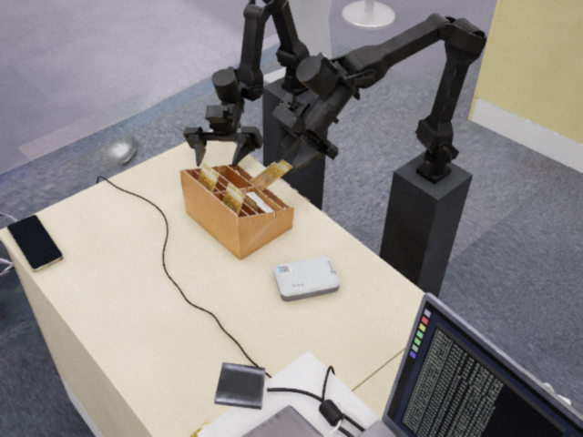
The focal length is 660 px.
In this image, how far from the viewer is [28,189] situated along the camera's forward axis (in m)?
2.651

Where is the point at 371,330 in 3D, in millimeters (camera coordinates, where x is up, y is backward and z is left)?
(-222, -1304, -157)

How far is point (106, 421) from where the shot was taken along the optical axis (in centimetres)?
158.1

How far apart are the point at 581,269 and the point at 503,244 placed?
286 millimetres

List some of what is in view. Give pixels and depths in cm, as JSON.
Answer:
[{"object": "wooden card organizer box", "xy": [276, 224], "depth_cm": 144.6}, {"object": "black smartphone", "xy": [46, 248], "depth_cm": 142.8}, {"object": "light grey box", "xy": [294, 287], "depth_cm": 134.4}]

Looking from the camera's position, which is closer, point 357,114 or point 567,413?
point 567,413

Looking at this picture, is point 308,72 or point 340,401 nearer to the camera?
point 340,401

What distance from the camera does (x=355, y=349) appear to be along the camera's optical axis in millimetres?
1273

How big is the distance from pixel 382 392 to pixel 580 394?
3.715 feet

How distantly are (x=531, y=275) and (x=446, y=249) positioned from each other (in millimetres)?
728

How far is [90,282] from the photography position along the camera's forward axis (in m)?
1.375

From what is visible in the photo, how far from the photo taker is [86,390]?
159.9 centimetres

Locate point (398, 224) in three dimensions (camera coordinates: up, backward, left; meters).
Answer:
(-0.016, -1.741, -0.282)

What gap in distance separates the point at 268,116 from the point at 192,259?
679mm

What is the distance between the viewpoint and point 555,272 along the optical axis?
2398mm

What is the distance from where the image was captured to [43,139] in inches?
113.43

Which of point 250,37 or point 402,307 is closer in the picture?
point 402,307

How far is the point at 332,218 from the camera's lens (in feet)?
8.444
